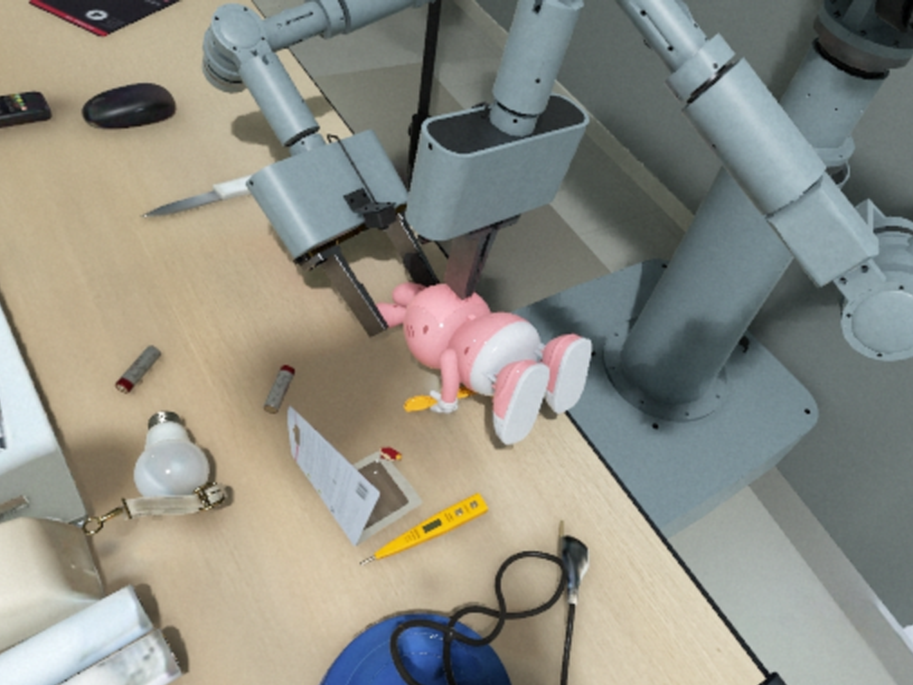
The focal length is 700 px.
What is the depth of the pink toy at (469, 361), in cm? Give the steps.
Actual size ≈ 17.6 cm
Edge pixels: (406, 340), (578, 397)
Size in the image = √((578 − 406)² + (397 − 340)²) = 181 px
Distance = focal length × actual size ÷ size in the image = 700 × 17.6 ÷ 181 = 68.1 cm
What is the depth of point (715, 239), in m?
1.038
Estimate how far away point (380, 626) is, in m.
0.528
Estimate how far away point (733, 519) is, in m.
1.596
